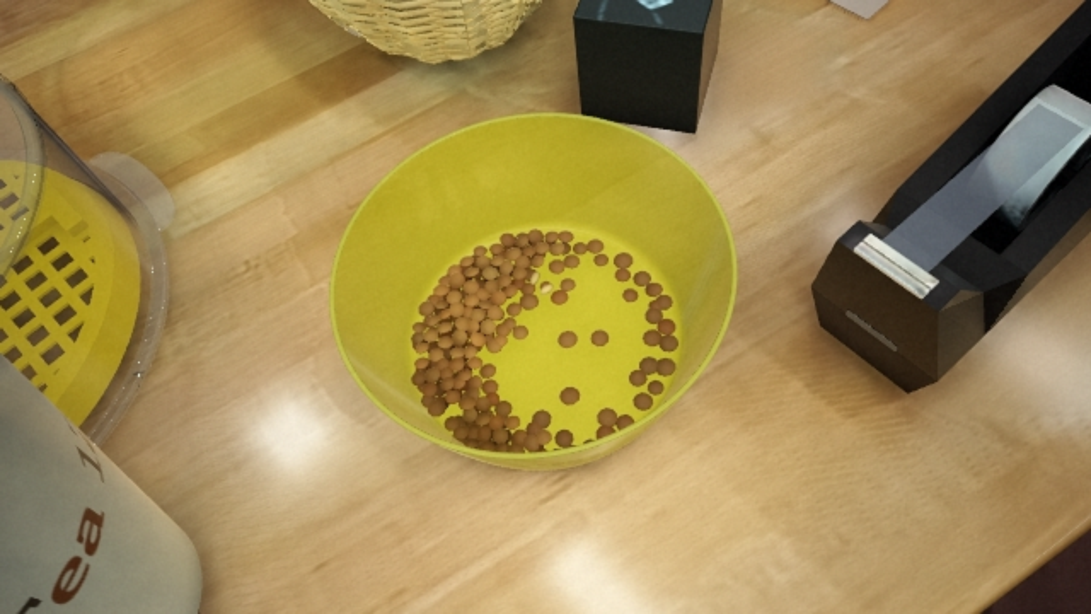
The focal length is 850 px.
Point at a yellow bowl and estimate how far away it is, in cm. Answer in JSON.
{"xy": [517, 186], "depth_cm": 29.8}
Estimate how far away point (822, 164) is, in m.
0.316
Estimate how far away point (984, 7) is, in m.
0.349
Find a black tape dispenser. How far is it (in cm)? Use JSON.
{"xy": [880, 304], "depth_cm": 23.2}
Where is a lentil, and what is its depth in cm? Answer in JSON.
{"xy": [524, 248], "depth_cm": 30.3}
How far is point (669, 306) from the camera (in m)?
0.286
